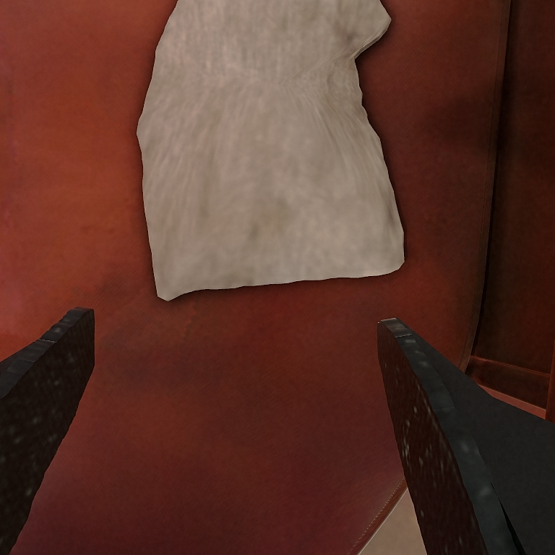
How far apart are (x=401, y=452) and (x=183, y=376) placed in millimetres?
182

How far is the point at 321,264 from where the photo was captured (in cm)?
22.9

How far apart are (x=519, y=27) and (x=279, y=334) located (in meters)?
0.218

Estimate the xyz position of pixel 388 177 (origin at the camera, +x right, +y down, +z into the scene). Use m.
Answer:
(0.060, -0.055, 0.233)

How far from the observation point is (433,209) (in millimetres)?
237

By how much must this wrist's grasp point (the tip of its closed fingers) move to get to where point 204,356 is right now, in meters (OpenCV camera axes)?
(-0.032, 0.034, 0.147)

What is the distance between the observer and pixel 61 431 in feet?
0.223

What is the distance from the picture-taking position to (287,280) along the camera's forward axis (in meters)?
0.230

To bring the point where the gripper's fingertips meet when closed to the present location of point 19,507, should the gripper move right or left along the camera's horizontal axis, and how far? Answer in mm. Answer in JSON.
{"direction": "left", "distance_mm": 27}

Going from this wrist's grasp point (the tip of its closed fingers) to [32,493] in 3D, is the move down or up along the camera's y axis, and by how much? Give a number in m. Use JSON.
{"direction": "down", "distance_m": 0.021}

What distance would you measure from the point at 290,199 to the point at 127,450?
0.529ft

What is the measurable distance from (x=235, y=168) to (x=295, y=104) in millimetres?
47

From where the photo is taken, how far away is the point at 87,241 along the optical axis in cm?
23.4

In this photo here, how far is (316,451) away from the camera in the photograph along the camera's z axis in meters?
0.231

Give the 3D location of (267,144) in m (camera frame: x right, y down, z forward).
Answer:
(-0.005, -0.072, 0.229)

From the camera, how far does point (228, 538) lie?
0.229 m

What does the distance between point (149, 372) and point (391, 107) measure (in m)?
0.198

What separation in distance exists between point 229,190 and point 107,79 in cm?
9.5

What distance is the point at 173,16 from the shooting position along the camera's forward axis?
0.234 m

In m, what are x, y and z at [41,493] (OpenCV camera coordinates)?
(-0.126, 0.116, 0.229)

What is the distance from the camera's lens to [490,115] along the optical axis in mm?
239

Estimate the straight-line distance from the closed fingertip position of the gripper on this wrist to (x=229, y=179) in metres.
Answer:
0.156
